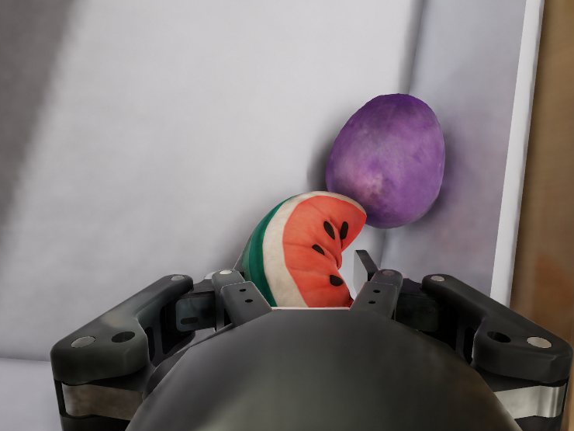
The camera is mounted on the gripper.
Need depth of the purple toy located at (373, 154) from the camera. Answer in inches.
7.3 in
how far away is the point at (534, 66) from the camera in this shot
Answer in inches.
6.9 in
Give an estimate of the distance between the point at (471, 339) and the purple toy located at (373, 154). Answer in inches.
4.1 in
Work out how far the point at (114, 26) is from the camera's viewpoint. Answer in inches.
7.9 in
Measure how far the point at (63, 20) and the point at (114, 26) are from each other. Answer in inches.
1.0 in
